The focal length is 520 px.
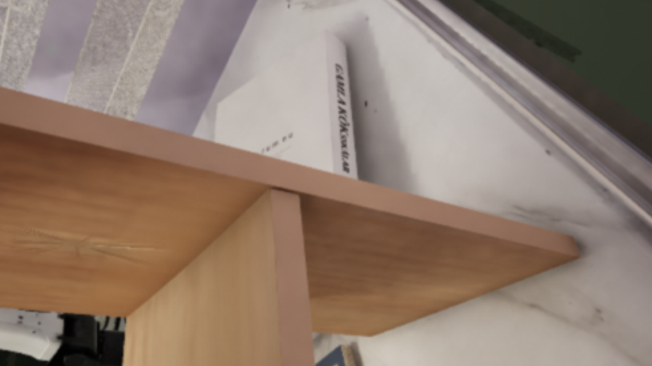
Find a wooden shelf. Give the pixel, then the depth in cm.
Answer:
(205,261), 25.4 cm

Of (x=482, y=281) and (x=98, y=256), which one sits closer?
(x=98, y=256)

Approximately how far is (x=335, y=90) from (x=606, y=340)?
324 mm

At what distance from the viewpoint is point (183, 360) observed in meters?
0.25

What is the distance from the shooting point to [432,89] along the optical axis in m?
0.46

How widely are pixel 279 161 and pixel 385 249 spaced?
95 millimetres

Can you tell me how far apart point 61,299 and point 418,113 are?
320 millimetres

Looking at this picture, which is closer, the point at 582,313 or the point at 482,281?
the point at 582,313

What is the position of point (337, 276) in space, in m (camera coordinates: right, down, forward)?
(0.007, 0.055, 0.312)

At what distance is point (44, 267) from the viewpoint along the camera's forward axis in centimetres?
25.6

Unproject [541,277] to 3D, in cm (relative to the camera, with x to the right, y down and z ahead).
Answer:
(13.6, 6.0, 34.5)

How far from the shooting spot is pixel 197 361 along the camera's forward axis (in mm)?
239

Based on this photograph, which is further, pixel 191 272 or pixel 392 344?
pixel 392 344

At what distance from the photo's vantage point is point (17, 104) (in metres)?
0.16

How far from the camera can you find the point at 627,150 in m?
0.33

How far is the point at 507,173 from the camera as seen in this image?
38.1 cm

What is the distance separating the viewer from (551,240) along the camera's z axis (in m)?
0.31

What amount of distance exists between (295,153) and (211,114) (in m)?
0.44
